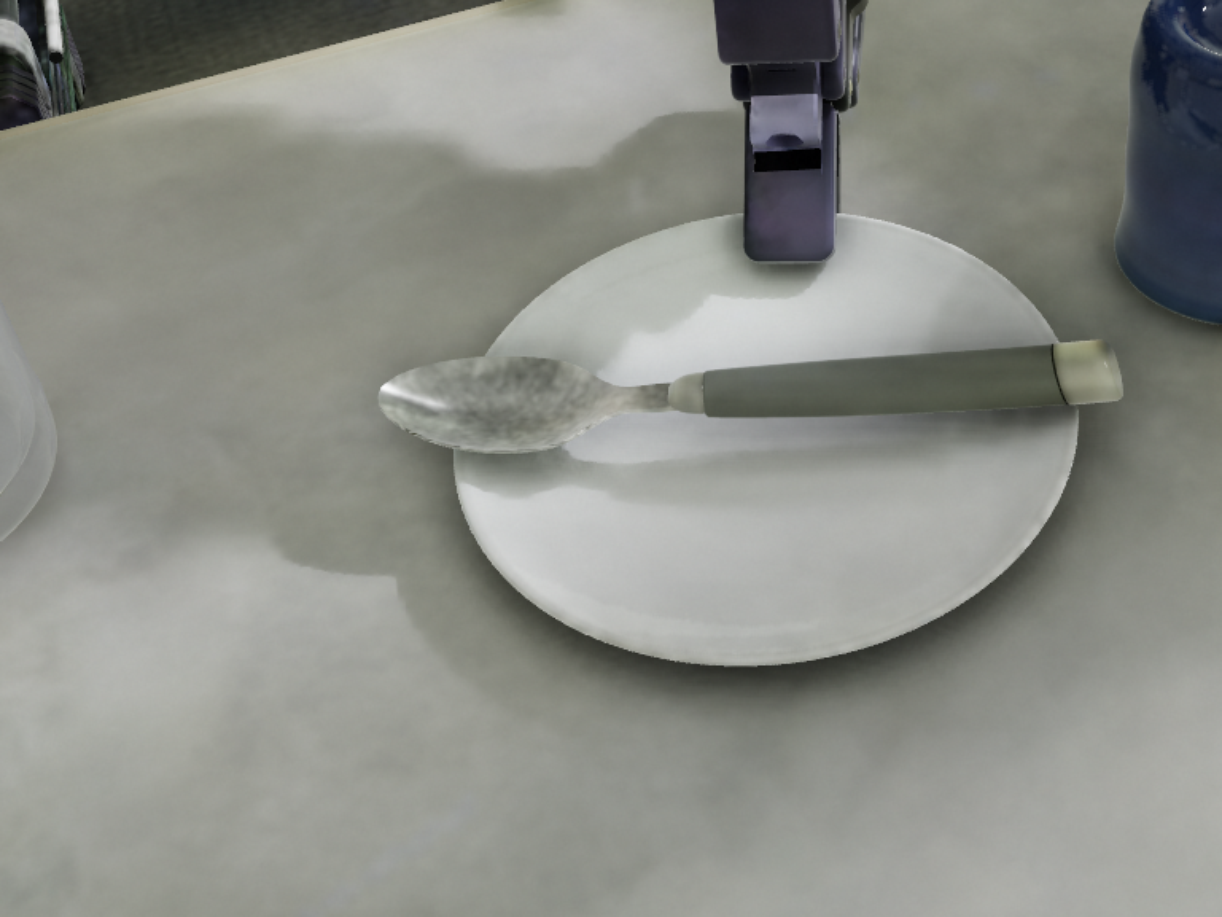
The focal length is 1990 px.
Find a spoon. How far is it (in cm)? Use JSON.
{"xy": [460, 405], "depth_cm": 45.9}
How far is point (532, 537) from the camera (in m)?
0.436
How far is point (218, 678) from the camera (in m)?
0.434
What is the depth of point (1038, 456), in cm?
42.9
